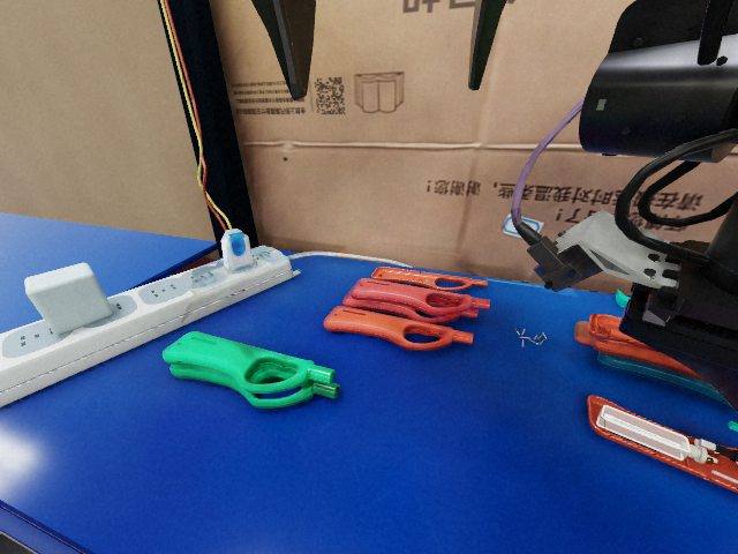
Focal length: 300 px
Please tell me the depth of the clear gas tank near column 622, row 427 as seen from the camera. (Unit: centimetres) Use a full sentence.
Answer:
The depth of the clear gas tank near column 622, row 427 is 21.0 centimetres.
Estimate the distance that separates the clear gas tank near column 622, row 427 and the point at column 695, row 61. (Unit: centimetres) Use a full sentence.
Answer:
The real-world distance between the clear gas tank near column 622, row 427 and the point at column 695, row 61 is approximately 21.9 centimetres.
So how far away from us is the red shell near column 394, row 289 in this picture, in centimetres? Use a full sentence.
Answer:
The camera's distance to the red shell near column 394, row 289 comes out to 34.0 centimetres.
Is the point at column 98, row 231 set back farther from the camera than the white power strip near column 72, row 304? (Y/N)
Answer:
Y
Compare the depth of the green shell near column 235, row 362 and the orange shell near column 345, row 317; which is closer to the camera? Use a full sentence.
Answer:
Measured from the camera, the closer of the green shell near column 235, row 362 and the orange shell near column 345, row 317 is the green shell.
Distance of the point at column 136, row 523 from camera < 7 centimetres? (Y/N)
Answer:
N
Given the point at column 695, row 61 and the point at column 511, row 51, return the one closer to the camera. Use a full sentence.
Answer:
Between the point at column 695, row 61 and the point at column 511, row 51, the one closer to the camera is the point at column 695, row 61.
